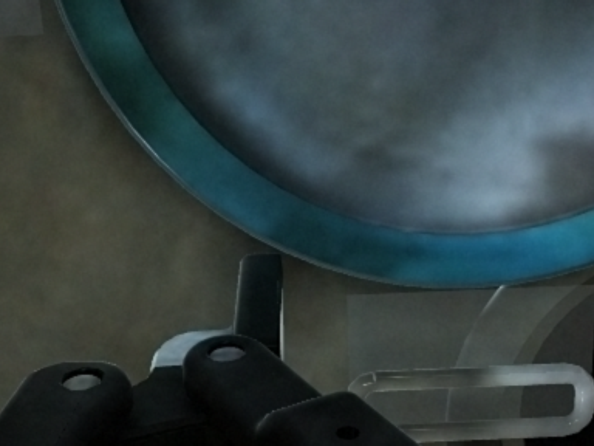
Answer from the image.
extra camera distance pixel (x=20, y=250) compared to pixel (x=256, y=37) - 3 centimetres
pixel (x=153, y=305) or pixel (x=23, y=440) in front - pixel (x=23, y=440)
pixel (x=500, y=22) camera distance - 15 centimetres
